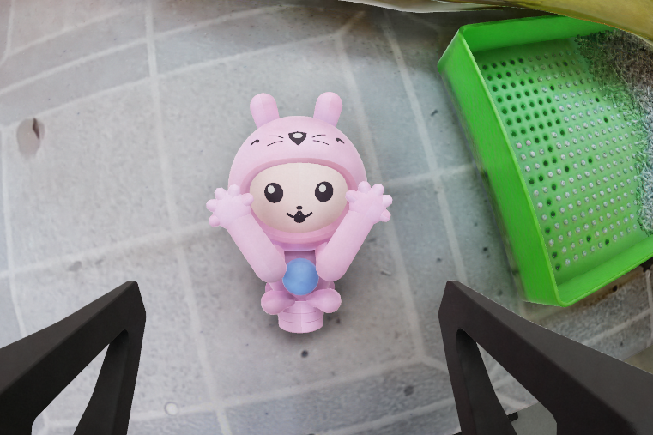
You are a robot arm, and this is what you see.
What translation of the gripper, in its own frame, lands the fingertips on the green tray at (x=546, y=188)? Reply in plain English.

Using the gripper's own axes, the move from the fingertips to the green tray at (x=546, y=188) is 5.5 inches to the right, 0.4 inches down and 3.6 inches forward.

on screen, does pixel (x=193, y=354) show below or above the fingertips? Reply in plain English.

Pixel (x=193, y=354) appears below the fingertips in the photo.

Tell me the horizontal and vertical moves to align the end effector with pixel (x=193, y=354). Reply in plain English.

The horizontal and vertical correction to target pixel (x=193, y=354) is 2.0 inches to the left and 3.1 inches down.

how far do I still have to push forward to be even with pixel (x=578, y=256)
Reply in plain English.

Along the gripper's pointing direction, pixel (x=578, y=256) lies ahead of the fingertips by 2.7 inches.

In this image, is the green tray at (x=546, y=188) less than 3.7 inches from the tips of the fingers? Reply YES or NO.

NO.

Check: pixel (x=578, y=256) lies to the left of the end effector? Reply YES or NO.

NO.

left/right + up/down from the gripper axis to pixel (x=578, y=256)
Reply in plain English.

To line the gripper up with pixel (x=578, y=256) in its own frame, it should move 6.3 inches to the right and 1.7 inches down.

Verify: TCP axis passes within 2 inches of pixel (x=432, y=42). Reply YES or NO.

NO.

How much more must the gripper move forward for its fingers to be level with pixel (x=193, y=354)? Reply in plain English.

Moving straight along its axis, the tool tip reaches the level of pixel (x=193, y=354) after 1.9 inches.

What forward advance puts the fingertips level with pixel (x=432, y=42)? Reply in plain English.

Measured along the approach axis, the fingertips are short of pixel (x=432, y=42) by 6.0 inches.

